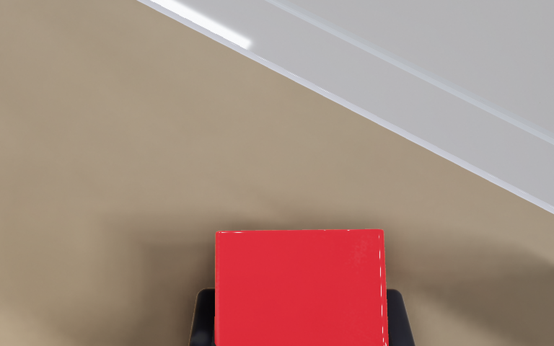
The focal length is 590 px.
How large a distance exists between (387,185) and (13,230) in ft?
0.303

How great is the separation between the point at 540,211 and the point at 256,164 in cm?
7.0

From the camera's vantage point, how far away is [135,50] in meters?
0.152

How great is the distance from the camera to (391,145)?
146 mm

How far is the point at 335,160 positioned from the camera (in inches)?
5.73

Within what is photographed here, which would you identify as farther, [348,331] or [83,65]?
[83,65]

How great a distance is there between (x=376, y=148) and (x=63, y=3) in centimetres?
9.0

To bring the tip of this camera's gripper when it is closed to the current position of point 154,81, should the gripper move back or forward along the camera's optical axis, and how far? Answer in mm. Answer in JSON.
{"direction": "forward", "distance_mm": 21}

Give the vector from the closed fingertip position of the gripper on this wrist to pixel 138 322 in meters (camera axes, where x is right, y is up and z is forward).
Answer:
(-0.038, -0.003, 0.010)

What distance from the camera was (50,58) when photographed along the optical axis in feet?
0.499

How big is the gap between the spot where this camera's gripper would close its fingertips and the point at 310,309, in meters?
0.023

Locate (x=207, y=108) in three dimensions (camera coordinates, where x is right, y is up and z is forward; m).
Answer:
(-0.018, 0.016, 0.149)

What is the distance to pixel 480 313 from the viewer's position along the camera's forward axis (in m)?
0.138

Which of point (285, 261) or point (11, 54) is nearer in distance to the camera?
point (285, 261)

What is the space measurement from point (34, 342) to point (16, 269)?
0.71 inches

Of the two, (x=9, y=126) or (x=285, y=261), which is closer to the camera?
(x=285, y=261)

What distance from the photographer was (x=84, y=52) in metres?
0.152

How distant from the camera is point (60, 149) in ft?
0.485

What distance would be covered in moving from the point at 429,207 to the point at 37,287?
96 millimetres

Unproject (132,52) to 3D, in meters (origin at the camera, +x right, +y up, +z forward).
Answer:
(-0.037, 0.031, 0.152)

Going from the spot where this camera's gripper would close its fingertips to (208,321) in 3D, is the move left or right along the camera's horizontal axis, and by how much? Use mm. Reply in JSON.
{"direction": "left", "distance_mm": 18}

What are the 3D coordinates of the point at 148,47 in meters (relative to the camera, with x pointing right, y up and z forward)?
(-0.033, 0.032, 0.152)

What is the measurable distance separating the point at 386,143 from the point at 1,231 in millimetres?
97

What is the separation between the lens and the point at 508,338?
0.137 meters

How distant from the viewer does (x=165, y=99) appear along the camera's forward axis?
0.490 feet
